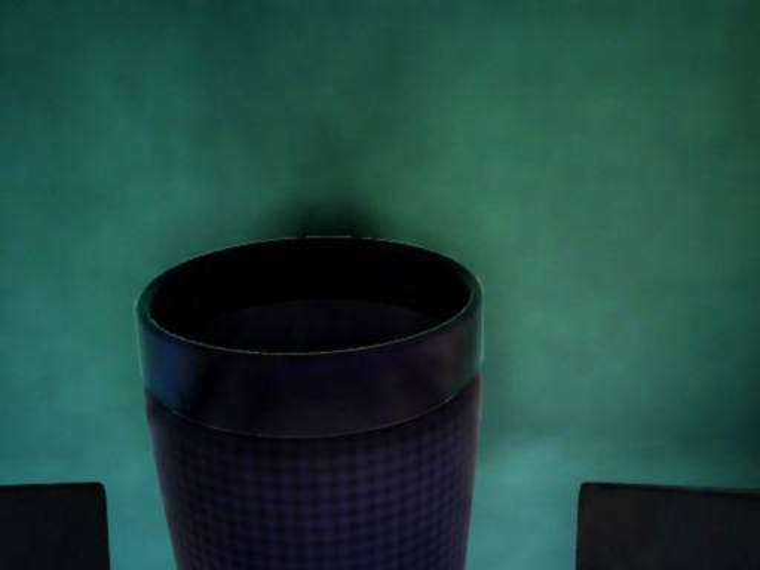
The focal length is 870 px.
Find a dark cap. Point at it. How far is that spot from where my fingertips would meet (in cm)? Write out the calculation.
Where the fingertips would meet: pixel (342, 538), depth ≈ 10.2 cm
Dark cap: pixel (364, 413), depth ≈ 7.7 cm
Forward = object depth - fingertip depth = 7.7 - 10.2 = -2.5 cm
Right of the fingertips ≈ 0.3 cm
Down from the fingertips ≈ -1.8 cm
Total distance = √(forward² + right² + down²) = √((-2.5)² + 0.3² + (-1.8)²) = 3.1 cm
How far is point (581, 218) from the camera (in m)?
0.108
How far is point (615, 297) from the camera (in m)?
0.112
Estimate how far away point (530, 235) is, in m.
0.109
